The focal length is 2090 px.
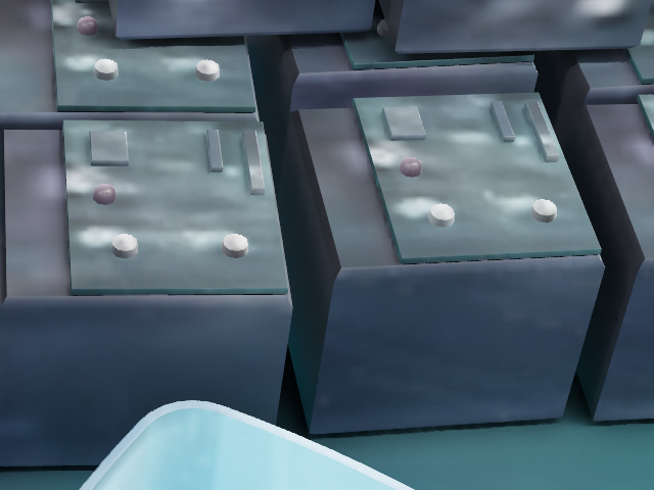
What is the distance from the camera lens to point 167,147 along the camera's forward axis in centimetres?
49.5

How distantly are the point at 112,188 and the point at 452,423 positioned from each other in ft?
0.347

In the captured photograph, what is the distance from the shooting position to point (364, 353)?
494 millimetres

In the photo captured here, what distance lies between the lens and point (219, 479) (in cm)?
44.2

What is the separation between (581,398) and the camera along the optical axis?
1.751ft

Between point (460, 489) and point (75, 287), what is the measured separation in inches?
4.41

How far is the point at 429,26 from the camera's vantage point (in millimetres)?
522

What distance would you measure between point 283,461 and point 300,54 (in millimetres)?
136

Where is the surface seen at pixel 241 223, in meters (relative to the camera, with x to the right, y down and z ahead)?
(-0.020, -0.005, 0.479)

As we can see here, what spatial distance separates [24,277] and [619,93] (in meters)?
0.167

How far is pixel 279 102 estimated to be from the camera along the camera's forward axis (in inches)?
21.32

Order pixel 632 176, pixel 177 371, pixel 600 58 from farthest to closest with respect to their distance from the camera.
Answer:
pixel 600 58 → pixel 632 176 → pixel 177 371

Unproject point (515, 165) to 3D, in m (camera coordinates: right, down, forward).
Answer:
(0.046, -0.019, 0.505)

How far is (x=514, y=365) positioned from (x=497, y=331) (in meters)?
0.014

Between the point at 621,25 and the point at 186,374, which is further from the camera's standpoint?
the point at 621,25

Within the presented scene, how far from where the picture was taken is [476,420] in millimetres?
519

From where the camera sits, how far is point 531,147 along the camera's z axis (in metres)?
0.511

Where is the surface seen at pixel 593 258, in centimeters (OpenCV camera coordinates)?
(6.2, 0.3, 48.8)

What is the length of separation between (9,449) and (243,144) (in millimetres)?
91

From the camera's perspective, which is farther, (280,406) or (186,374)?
(280,406)

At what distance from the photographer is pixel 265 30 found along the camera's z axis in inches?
20.64

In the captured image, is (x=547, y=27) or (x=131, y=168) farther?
(x=547, y=27)

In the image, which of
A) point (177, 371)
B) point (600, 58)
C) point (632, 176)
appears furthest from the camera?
point (600, 58)
